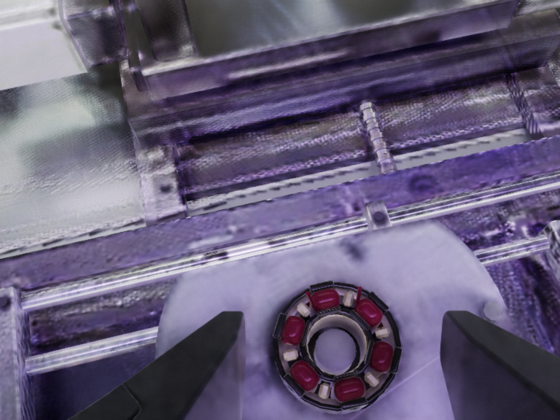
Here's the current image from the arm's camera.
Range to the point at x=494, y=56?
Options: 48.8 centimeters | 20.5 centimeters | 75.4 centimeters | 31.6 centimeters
48.8 centimeters

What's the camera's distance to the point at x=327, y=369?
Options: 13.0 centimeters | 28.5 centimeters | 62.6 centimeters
13.0 centimeters

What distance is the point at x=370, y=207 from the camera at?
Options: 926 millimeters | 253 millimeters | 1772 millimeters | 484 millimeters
253 millimeters

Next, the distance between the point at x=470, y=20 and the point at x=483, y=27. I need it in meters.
0.017 meters

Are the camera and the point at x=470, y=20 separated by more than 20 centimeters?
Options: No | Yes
Yes

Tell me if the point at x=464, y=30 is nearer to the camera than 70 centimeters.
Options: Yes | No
Yes

